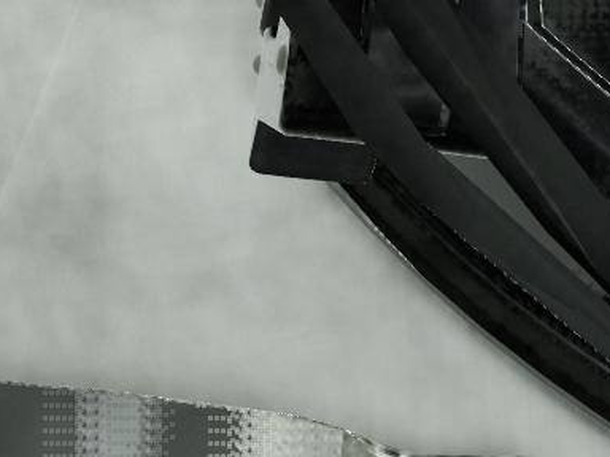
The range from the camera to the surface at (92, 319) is 373 mm.
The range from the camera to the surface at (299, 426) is 362 mm.
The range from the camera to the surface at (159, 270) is 376 mm.
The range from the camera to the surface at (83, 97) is 386 mm.
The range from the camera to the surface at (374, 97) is 175 mm.
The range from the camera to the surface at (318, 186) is 381 mm.
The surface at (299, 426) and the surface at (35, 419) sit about 57 mm from each other.
